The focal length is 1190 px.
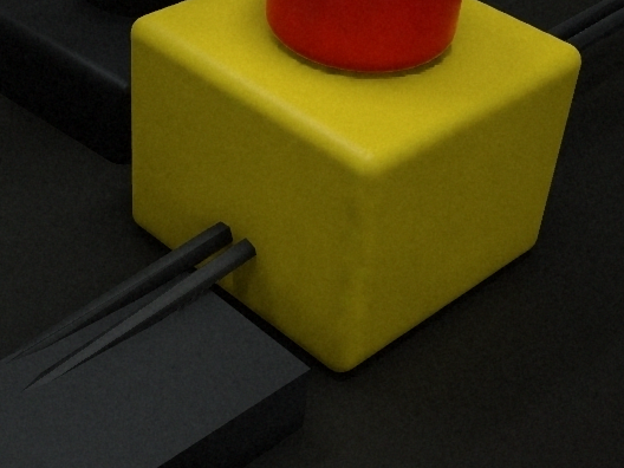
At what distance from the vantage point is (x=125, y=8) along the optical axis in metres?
0.309

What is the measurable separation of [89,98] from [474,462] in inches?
5.22

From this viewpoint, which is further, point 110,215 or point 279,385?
point 110,215

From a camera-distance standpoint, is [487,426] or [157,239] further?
[157,239]

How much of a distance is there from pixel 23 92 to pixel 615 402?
0.558ft

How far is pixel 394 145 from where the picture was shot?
0.216 meters

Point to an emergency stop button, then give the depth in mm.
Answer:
(283, 137), 224 mm

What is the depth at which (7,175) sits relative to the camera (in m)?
0.291

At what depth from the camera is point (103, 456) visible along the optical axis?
0.665 feet

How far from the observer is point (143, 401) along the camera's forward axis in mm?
214

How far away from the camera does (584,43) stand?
32.2cm

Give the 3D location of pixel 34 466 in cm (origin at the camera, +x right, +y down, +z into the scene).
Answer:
(-4.7, 3.9, 19.9)

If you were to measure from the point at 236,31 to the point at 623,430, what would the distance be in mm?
113

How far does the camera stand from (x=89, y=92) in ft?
0.961

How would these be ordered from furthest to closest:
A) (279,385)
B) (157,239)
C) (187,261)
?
(157,239)
(187,261)
(279,385)

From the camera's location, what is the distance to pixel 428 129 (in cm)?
22.2

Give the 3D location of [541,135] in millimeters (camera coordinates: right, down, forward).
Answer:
(49, -21, 255)

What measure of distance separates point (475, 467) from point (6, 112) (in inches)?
6.31
